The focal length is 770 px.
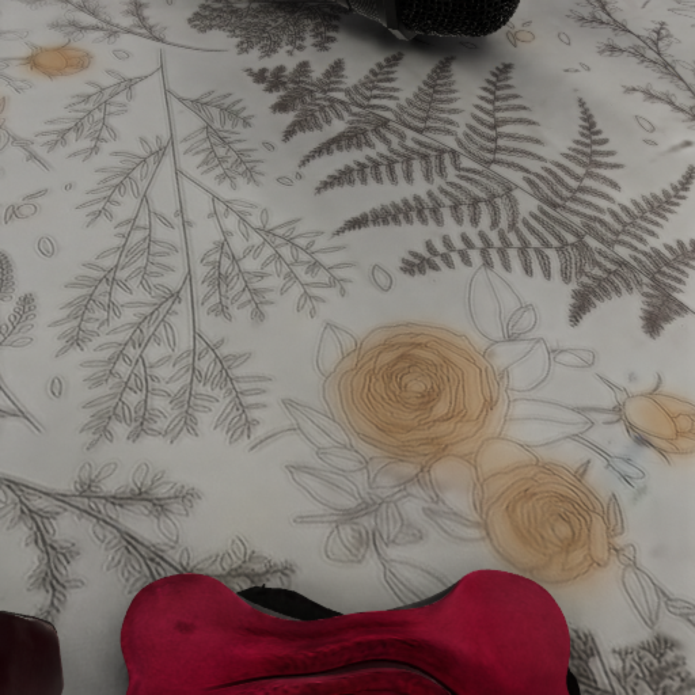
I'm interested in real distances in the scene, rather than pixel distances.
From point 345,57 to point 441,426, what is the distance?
149mm

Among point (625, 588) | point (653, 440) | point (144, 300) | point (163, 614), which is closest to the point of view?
point (163, 614)

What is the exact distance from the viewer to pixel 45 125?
23.9cm

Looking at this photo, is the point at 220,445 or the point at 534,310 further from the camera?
the point at 534,310

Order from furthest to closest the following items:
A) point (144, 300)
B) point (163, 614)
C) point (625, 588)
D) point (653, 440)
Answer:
point (144, 300) > point (653, 440) > point (625, 588) > point (163, 614)

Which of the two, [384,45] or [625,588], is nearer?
[625,588]

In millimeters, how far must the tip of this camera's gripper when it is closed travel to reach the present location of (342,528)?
53

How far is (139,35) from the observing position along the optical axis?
0.887 ft

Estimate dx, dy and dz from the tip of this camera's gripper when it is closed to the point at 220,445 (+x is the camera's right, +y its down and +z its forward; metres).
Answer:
(-0.033, -0.013, 0.064)

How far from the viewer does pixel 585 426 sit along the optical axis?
0.18 meters

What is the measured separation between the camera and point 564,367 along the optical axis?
186mm

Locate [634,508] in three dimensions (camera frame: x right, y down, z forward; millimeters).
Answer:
(61, 34, 164)

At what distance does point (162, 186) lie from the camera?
0.22 metres

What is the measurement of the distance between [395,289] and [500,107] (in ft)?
0.29

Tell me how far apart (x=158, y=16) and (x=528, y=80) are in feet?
0.44

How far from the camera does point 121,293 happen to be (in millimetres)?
198

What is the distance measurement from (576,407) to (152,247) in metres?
0.12

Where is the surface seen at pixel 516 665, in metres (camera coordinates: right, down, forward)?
(0.027, 0.051, 0.123)

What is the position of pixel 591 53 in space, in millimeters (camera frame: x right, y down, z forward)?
(85, -102, 270)

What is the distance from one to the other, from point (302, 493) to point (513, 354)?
0.06m

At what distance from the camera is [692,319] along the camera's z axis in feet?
0.64

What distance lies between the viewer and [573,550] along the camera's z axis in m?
0.16

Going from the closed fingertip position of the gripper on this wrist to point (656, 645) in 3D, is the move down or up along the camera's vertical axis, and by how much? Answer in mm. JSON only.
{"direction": "down", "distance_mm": 22}

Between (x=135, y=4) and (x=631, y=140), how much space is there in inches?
7.17

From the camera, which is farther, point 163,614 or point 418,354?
point 418,354

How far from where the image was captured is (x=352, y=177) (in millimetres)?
227

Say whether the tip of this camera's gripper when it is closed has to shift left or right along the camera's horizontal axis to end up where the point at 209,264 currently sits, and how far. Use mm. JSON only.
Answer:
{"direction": "left", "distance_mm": 42}
